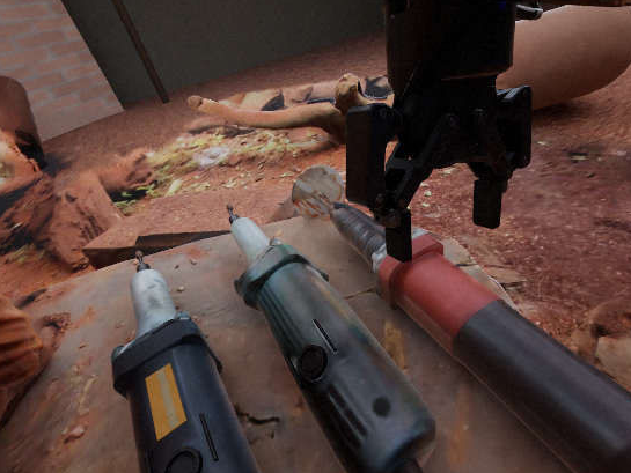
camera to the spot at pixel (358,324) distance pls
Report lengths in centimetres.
approximately 22.0 cm
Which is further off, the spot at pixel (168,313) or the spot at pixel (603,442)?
the spot at pixel (168,313)
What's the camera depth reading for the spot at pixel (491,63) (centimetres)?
approximately 16.5 cm
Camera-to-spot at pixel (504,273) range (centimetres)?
approximately 60.0 cm
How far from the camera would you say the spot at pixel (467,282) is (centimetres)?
approximately 22.7 cm
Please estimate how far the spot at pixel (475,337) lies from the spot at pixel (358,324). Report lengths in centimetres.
approximately 7.7 cm
